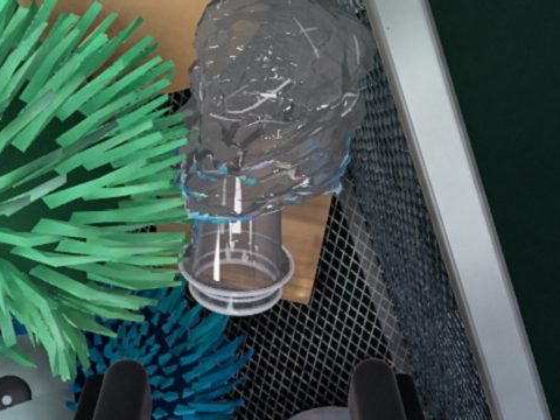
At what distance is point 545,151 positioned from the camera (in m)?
0.178

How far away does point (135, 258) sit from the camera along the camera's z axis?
0.419ft

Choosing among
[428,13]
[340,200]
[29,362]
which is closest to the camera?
[428,13]

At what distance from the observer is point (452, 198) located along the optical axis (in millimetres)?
109

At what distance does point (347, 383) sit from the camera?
7.72 inches

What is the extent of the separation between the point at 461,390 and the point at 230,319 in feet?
0.279

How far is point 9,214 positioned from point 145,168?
0.096 feet

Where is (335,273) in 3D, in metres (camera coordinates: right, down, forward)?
(0.019, 0.022, 0.192)

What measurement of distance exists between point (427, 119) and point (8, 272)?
0.086 meters

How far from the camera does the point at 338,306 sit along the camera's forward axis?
19.2 centimetres

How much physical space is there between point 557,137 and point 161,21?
4.90 inches

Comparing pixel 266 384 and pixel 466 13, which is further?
pixel 266 384

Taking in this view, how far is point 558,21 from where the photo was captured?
0.171m

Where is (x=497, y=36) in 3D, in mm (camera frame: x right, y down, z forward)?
(66, -53, 173)

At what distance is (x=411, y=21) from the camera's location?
4.08 inches

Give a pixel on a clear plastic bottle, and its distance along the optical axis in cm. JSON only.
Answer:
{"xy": [249, 106], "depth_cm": 11.1}

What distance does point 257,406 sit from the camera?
20.1 centimetres

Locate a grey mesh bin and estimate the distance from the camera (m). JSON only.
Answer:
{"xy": [506, 378], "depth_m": 0.114}

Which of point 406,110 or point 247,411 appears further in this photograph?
point 247,411
